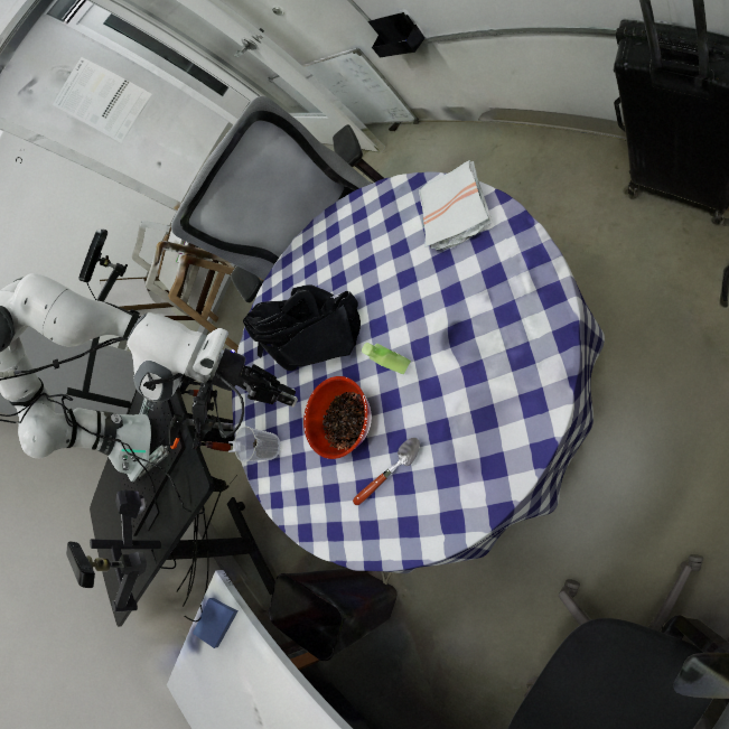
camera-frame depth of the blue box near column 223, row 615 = 0.852m.
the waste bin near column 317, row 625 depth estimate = 1.242m.
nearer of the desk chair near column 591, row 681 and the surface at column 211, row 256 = The desk chair near column 591, row 681.
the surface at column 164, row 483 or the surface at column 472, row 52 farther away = The surface at column 472, row 52.
